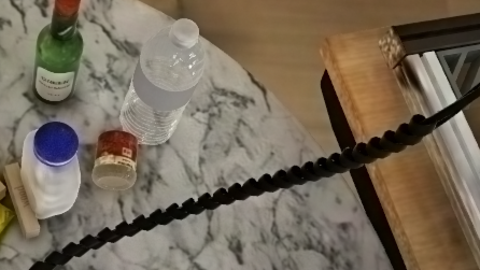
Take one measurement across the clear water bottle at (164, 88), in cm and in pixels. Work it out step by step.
Physical span ≈ 6.2 cm
Edges: (133, 75), (190, 99)
Span in the image = √((190 − 133)² + (99 − 75)²) = 62 px
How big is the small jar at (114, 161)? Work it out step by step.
Physical span ≈ 5.9 cm
Edges: (113, 190), (115, 137)
Span in the image = √((115 − 113)² + (190 − 137)²) = 53 px
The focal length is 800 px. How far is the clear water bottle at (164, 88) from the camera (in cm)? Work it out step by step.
Distance = focal length × physical span / span in the image = 800 × 6.2 / 62 = 80.0 cm
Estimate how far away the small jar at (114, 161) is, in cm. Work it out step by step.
Distance = focal length × physical span / span in the image = 800 × 5.9 / 53 = 89.1 cm
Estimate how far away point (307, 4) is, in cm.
196.6
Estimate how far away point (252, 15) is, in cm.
192.1
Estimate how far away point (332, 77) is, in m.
0.94
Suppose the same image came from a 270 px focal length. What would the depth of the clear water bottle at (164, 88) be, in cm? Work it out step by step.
Distance = focal length × physical span / span in the image = 270 × 6.2 / 62 = 27.0 cm
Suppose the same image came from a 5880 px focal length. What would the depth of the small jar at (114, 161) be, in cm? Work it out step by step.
Distance = focal length × physical span / span in the image = 5880 × 5.9 / 53 = 654.6 cm
